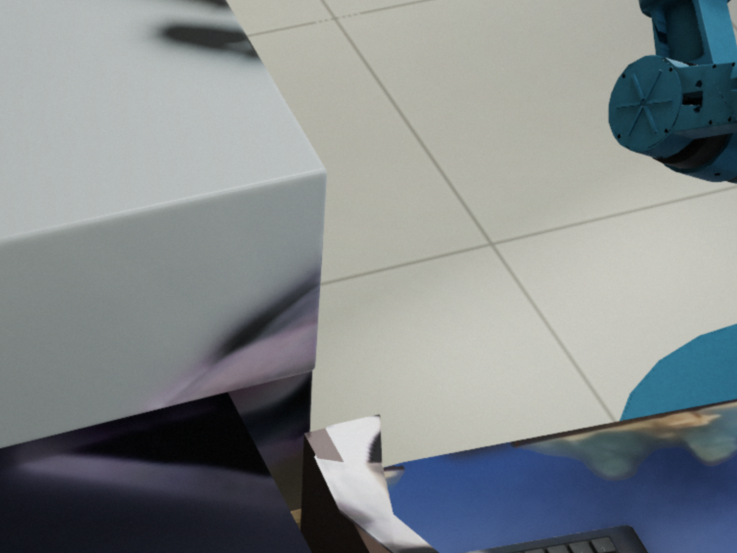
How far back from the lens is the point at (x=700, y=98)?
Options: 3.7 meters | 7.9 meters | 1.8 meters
1.8 meters
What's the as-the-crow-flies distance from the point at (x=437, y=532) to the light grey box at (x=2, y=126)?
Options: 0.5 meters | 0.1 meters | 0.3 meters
0.5 meters
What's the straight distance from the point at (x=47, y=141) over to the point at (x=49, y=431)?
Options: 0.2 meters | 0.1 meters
0.2 meters
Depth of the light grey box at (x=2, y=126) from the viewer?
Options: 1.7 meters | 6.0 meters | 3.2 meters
1.7 meters
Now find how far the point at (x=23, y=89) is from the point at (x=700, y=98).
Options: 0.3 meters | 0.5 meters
0.5 meters
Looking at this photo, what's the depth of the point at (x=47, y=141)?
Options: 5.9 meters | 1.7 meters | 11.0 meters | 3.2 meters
1.7 meters
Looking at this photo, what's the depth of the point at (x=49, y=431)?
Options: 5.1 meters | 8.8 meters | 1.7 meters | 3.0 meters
1.7 meters
